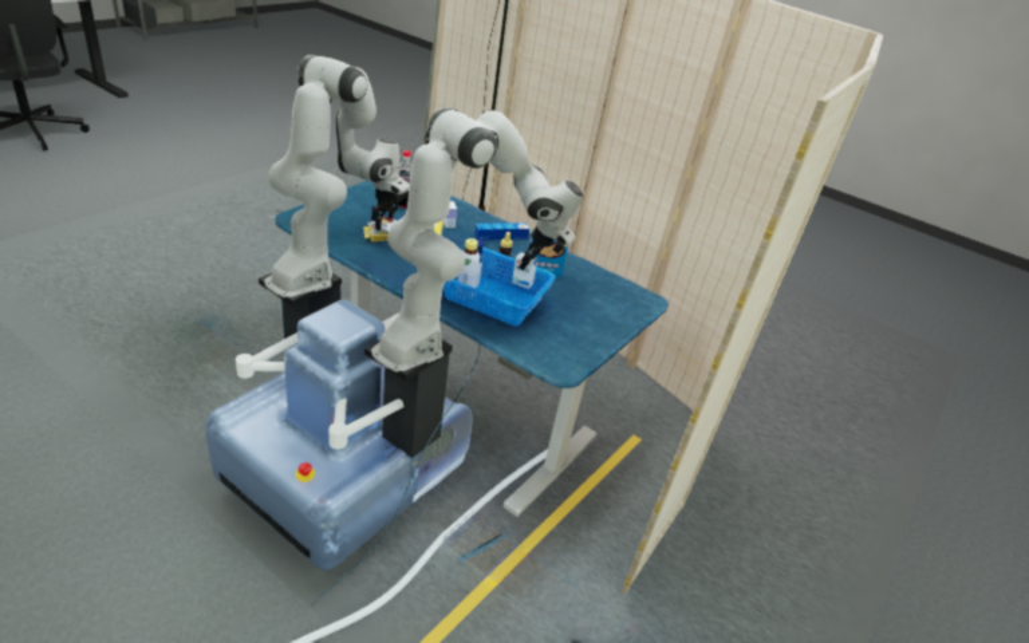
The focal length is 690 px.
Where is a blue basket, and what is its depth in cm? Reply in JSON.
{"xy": [516, 314], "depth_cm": 223.1}
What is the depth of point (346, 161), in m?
2.381
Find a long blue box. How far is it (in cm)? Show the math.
Pixel: (491, 232)
Edge pixels: (475, 231), (529, 231)
Size in the image = 529 - 475 = 54 px
Actual size ≈ 21.8 cm
Distance from the camera = focal length * actual size / size in the image = 690 * 21.8 / 54 = 278.6 cm
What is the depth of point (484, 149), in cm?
171.0
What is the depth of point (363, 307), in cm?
311.7
